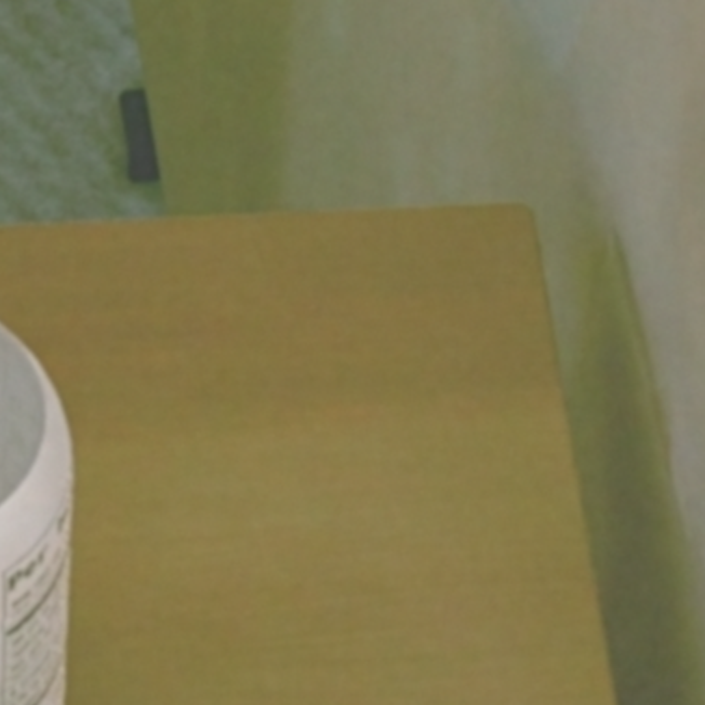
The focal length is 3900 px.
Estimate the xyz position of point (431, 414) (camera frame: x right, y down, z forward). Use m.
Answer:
(0.017, 0.014, 0.861)

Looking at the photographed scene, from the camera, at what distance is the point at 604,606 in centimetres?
95.2

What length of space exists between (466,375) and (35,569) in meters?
0.21

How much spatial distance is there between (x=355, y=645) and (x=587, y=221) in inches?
5.96

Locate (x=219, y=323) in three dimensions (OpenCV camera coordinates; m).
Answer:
(-0.030, -0.007, 0.870)

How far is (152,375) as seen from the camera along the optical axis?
2.824 ft

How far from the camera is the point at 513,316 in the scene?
0.88m

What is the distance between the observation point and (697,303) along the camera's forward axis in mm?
837

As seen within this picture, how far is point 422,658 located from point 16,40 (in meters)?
1.05

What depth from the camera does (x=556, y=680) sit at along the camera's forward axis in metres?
0.83

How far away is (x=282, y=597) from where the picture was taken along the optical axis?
2.730 feet

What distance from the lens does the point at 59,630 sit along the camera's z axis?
2.350 ft

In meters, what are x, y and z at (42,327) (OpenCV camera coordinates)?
(-0.069, -0.006, 0.865)

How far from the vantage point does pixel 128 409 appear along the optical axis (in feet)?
2.81

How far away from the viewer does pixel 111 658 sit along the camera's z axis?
82.0 centimetres

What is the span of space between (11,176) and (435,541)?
38.51 inches
